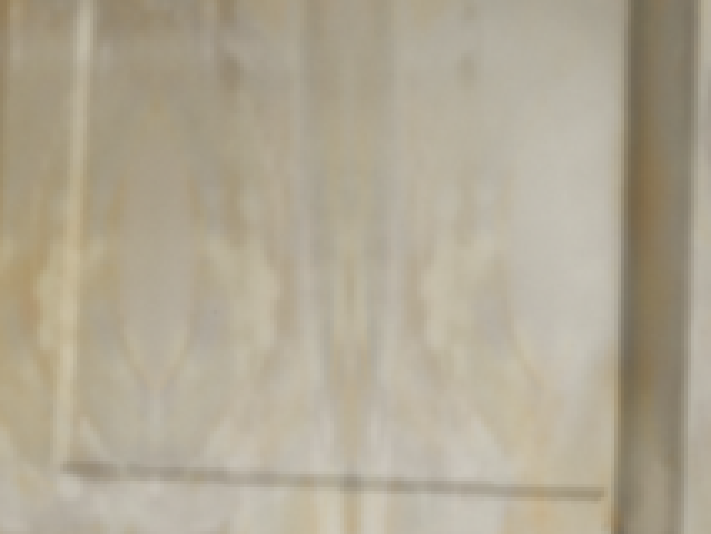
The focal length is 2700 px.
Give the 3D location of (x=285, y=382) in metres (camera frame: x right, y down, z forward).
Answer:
(-0.014, 0.023, 0.535)

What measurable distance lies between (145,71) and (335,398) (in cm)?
7.6

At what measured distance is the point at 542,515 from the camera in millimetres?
530

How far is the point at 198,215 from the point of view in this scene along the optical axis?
540mm

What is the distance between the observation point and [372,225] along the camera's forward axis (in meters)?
0.539

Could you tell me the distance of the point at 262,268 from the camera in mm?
538

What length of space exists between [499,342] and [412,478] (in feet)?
0.105

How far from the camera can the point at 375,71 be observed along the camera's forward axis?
0.543 meters

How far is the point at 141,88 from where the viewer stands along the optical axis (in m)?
0.543

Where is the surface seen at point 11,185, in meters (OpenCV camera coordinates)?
(-0.069, -0.016, 0.540)

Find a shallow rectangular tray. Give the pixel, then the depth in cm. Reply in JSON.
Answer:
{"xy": [345, 195], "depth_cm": 54.0}

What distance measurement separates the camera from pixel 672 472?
0.520 meters

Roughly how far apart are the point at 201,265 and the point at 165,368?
22 mm

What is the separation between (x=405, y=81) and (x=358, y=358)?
0.056m

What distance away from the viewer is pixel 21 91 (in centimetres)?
54.3
